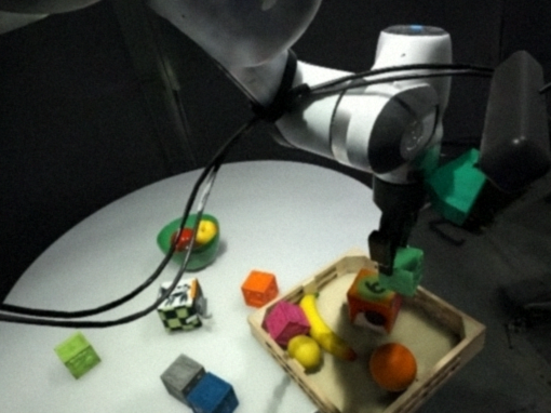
Order the surface at [536, 228] and the blue block near [220, 394] by distance to the camera: which is closest? Answer in a sentence.
The blue block near [220, 394] is the nearer one.
Work out how far the orange fruit near [394, 372] is from the camera's viewpoint. Tell me briefly.
Maybe 63.4cm.
need distance the orange fruit near [394, 372] to the green block near [401, 281]
Answer in a sentence.
It comes to 13.6cm.
Any idea how far the banana near [338, 348] is from the multicoloured cube near [375, 301]? Answer in a sentence.
It comes to 10.3cm.
